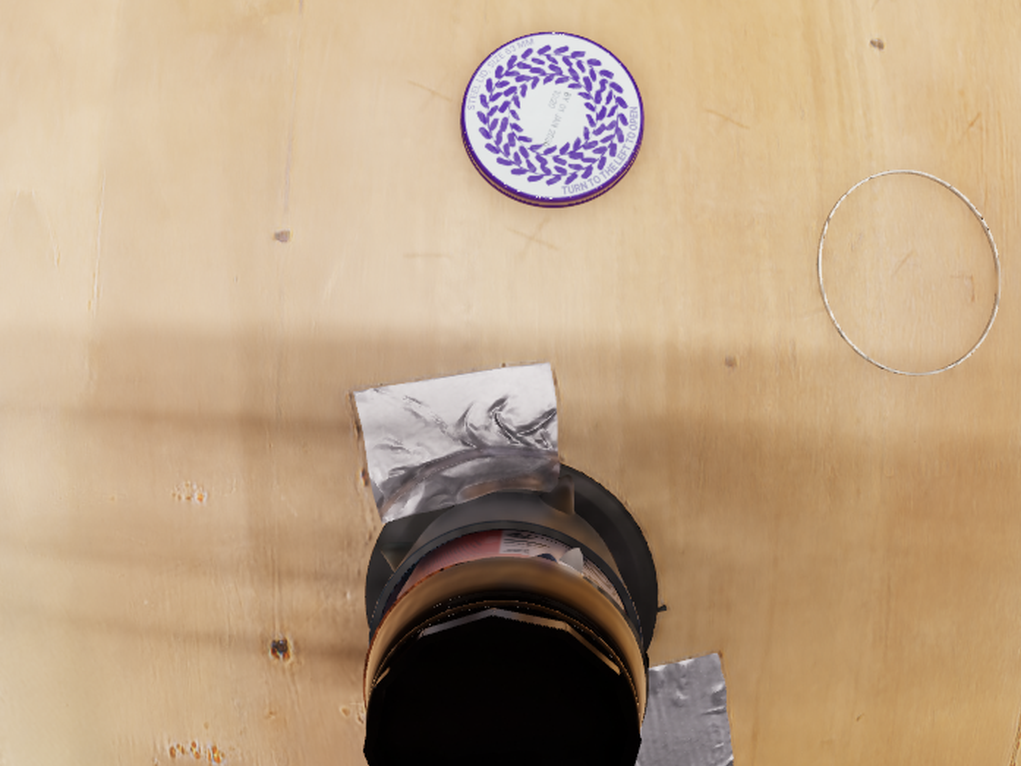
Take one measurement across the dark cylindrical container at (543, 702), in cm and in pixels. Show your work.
Actual size: about 6.5 cm
Opposite edges: (363, 673), (643, 719)
Apparent size = sqrt((643 - 363)^2 + (719 - 673)^2) = 284 px
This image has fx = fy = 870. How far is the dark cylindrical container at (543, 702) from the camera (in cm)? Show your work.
Depth = focal length * actual size / apparent size = 870 * 6.5 / 284 = 19.9 cm
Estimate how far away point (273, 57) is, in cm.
30.2
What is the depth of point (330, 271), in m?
0.30
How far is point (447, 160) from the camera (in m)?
0.30
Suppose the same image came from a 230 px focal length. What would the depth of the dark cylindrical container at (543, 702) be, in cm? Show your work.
Depth = focal length * actual size / apparent size = 230 * 6.5 / 284 = 5.3 cm
